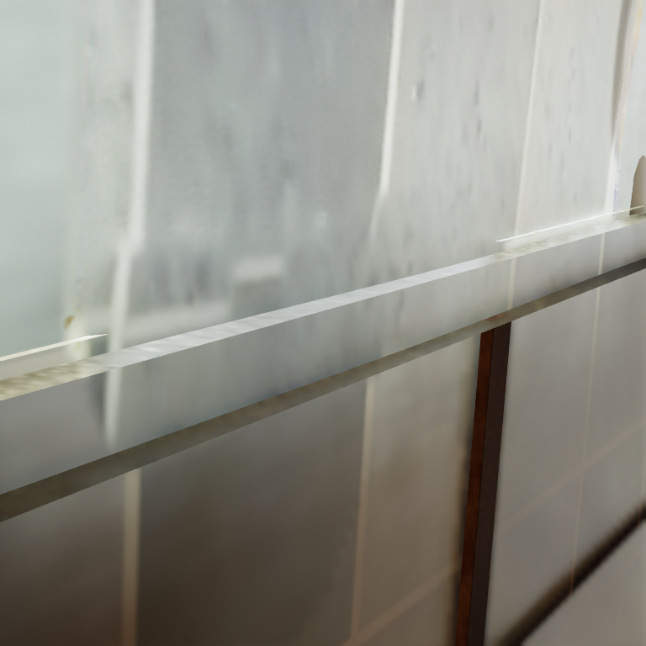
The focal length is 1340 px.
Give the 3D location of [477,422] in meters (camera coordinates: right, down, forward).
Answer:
(0.053, 0.034, 0.458)

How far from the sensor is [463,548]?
467 millimetres

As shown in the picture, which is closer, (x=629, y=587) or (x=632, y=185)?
(x=632, y=185)

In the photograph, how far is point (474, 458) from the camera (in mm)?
461

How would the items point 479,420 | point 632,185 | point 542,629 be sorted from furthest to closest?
point 632,185
point 542,629
point 479,420

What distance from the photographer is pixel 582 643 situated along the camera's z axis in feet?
1.993

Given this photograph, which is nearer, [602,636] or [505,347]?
[505,347]

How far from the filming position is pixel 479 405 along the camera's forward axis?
0.457 metres

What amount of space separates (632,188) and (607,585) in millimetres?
187

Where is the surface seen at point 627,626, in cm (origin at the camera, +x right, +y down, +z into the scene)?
(15.6, 15.5, 68.1)

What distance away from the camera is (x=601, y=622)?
2.076 ft

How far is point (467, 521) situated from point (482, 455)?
0.081 feet

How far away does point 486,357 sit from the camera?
0.453 meters

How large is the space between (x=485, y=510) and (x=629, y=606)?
0.799ft

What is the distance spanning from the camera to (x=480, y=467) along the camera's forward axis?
460 mm

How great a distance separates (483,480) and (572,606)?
149mm

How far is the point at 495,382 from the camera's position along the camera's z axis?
1.510 ft

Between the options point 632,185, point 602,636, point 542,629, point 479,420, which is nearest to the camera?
point 479,420

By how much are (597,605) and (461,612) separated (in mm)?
172

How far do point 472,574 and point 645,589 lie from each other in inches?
10.63

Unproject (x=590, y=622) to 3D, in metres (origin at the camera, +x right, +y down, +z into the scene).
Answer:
(0.123, 0.137, 0.614)

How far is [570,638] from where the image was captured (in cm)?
58.8

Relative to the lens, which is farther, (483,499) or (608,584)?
(608,584)
